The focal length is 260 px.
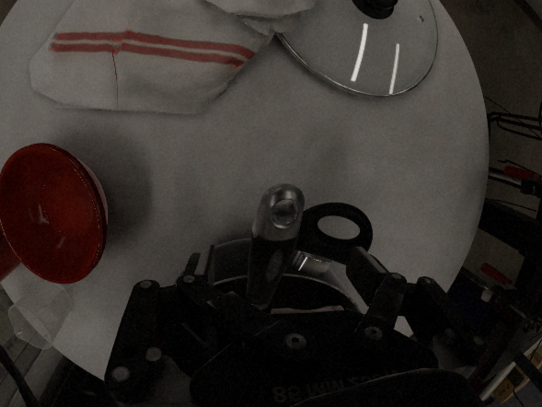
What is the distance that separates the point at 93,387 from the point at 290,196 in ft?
2.47

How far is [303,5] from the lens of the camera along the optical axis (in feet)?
0.69

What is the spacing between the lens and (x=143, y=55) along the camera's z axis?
211 mm

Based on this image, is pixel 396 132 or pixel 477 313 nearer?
pixel 396 132

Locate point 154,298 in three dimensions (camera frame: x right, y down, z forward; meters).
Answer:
(-0.045, 0.037, 0.090)

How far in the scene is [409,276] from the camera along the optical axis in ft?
1.24

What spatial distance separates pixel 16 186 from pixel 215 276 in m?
0.27

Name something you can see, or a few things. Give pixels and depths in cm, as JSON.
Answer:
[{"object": "clear measuring cup", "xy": [28, 319], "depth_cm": 24.4}, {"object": "red bowl", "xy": [49, 183], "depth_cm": 24.0}, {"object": "black spoon", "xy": [267, 260], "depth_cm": 16.0}]

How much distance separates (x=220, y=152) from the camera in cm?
28.1

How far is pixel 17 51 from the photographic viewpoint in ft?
0.61

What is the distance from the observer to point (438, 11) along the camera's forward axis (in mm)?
261

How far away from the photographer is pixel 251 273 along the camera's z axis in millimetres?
177

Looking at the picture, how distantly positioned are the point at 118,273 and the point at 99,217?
0.13 meters

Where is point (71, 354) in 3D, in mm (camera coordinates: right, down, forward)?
(-379, 288, 332)

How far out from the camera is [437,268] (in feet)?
1.27

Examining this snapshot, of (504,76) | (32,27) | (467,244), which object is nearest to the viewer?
(32,27)

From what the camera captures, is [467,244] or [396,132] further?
[467,244]

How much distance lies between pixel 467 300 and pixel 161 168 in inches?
72.95
